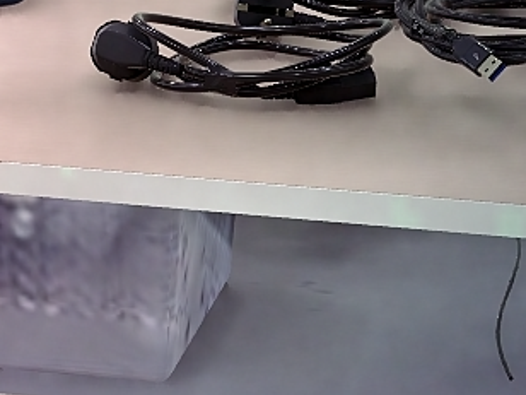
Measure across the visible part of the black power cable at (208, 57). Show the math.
True size ≈ 17.0 cm
Edges: (90, 54), (373, 62)
Apparent size = √((373 - 90)² + (62 - 54)²) = 283 px
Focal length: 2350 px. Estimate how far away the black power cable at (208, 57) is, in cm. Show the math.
Distance from the camera = focal length · true size / apparent size = 2350 · 17.0 / 283 = 141.2 cm
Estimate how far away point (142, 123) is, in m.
1.339
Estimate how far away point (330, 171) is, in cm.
125.5
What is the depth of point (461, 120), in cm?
136.8
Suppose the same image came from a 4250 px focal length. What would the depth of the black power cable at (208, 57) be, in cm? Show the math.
Distance from the camera = focal length · true size / apparent size = 4250 · 17.0 / 283 = 255.3 cm
